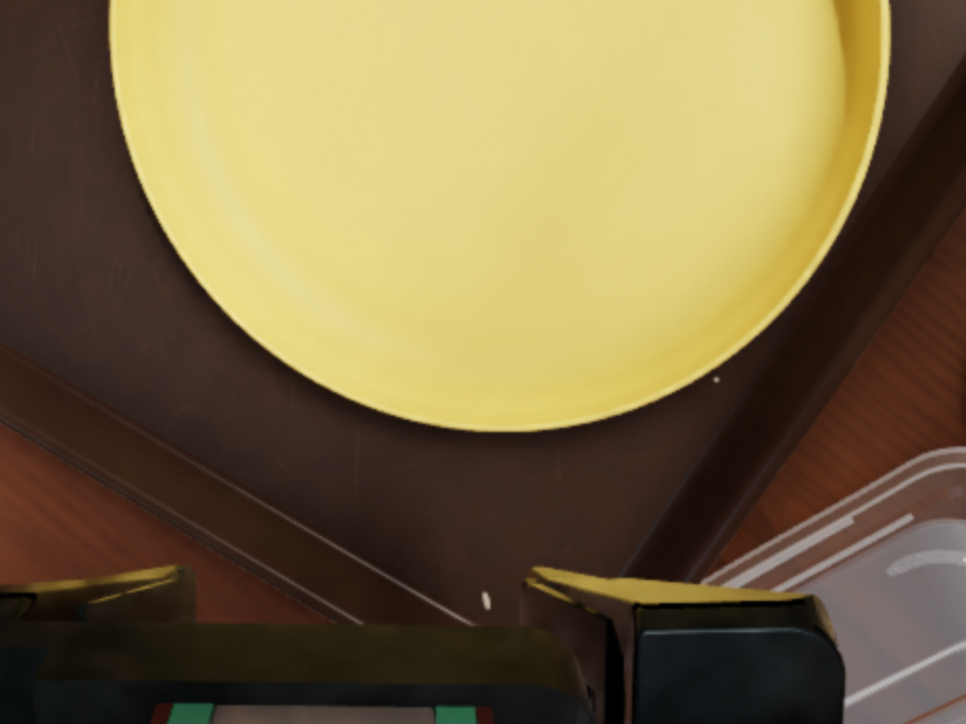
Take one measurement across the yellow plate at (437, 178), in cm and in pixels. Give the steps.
Actual span ≈ 18.8 cm
Edges: (110, 61), (888, 61)
Span in pixels = 888 − 110 = 778 px
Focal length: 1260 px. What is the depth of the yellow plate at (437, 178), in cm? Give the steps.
Depth = focal length × actual span ÷ span in pixels = 1260 × 18.8 ÷ 778 = 30.4 cm
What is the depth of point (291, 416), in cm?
36.2
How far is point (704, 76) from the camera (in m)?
0.30
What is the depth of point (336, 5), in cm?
31.9
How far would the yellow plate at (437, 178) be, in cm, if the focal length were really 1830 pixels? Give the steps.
Depth = focal length × actual span ÷ span in pixels = 1830 × 18.8 ÷ 778 = 44.2 cm
